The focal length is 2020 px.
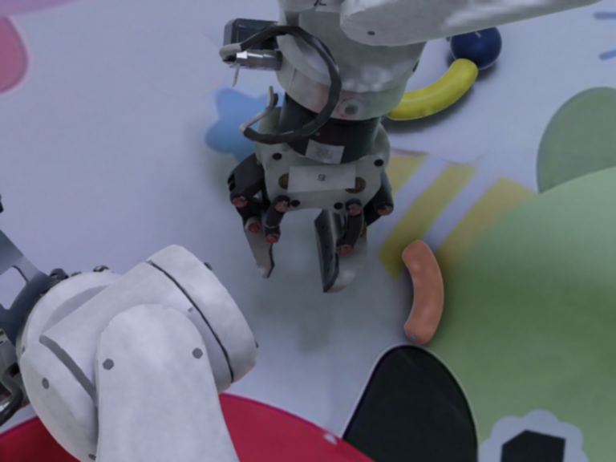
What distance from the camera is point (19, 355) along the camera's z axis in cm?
107.0

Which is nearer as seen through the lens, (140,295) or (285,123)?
(140,295)

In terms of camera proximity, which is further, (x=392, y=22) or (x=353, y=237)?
(x=353, y=237)

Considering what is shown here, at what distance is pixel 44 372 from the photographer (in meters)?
0.966

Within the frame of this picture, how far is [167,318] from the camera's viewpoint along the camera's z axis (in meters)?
0.960

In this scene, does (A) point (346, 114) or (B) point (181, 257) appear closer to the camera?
(B) point (181, 257)

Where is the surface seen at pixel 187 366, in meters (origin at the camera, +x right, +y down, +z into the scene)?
(-0.057, 0.064, 0.953)

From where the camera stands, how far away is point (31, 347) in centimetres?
98.4

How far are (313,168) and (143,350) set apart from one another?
0.248 metres

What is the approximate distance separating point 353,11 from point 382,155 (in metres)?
0.141

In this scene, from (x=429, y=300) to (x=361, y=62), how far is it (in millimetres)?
232

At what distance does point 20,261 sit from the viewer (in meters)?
1.083

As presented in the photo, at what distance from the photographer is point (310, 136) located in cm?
114.0

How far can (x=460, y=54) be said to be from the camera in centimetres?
135.7

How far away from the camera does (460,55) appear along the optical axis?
135.7 centimetres

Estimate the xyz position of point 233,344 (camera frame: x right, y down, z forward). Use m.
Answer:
(-0.037, 0.055, 0.987)

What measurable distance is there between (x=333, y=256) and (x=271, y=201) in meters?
0.067

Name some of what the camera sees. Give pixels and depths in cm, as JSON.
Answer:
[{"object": "pink curved stick", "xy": [429, 271], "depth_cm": 129.3}]
